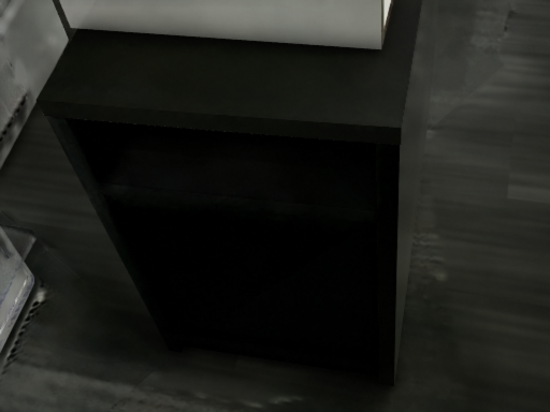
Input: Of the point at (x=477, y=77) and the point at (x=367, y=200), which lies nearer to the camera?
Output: The point at (x=367, y=200).
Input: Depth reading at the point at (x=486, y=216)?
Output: 110.4 cm.
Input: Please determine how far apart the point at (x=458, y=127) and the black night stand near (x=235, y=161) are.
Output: 61.3 cm.
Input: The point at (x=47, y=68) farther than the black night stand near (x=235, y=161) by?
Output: 67.2 cm.
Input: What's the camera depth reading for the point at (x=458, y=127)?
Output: 122.0 cm.
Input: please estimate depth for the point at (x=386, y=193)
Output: 63.7 cm.
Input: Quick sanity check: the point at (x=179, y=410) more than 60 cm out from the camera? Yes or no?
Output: Yes.
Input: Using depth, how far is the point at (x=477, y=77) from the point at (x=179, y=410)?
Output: 75.8 cm.
